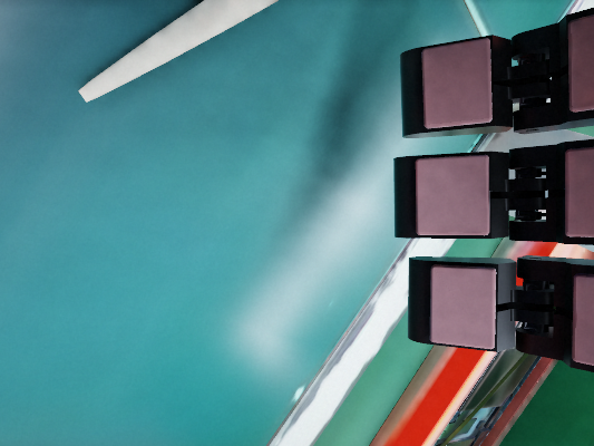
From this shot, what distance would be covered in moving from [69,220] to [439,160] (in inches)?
4.57

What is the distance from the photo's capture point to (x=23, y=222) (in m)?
0.13

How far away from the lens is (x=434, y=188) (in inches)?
5.48

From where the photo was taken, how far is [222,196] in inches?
6.83

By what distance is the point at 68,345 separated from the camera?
16.2 centimetres

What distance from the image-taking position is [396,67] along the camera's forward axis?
19.8cm

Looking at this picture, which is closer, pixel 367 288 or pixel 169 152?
pixel 169 152

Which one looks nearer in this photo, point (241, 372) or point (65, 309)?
point (65, 309)

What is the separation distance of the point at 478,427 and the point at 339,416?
0.713 ft

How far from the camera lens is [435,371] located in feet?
1.18

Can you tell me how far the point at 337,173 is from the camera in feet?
0.68

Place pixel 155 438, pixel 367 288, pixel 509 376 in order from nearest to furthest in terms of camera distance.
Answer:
pixel 155 438 → pixel 367 288 → pixel 509 376

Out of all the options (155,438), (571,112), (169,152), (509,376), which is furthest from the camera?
(509,376)

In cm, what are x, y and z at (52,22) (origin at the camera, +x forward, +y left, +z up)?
(11.6, 6.3, 5.2)

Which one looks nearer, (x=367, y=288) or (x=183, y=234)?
(x=183, y=234)

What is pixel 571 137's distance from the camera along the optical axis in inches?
9.33

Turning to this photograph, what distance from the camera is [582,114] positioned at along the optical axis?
123 mm

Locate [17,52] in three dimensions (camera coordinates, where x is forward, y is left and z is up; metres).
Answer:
(0.114, 0.072, 0.043)

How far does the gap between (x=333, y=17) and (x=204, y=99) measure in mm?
58

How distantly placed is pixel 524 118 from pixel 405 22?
3.06 inches

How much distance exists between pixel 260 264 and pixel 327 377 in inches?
4.40

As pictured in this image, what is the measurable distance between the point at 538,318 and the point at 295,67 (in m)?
0.12

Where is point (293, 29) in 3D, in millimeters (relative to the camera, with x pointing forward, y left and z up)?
(160, 1, 68)
